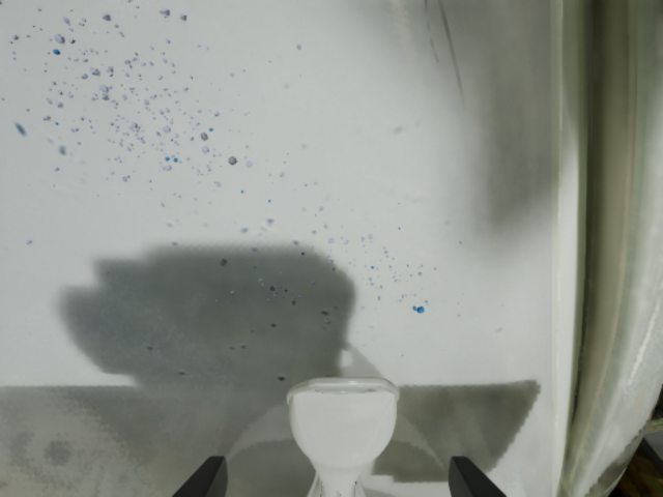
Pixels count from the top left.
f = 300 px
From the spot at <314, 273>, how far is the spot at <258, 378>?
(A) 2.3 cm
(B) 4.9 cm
(B)
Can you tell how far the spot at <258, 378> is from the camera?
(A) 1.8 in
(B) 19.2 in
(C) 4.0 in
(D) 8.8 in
(C)
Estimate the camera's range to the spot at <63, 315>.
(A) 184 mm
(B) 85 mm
(B)
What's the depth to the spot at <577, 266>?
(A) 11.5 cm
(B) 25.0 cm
(A)
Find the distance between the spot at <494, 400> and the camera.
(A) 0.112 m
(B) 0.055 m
(A)
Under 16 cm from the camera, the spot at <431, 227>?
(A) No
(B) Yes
(B)
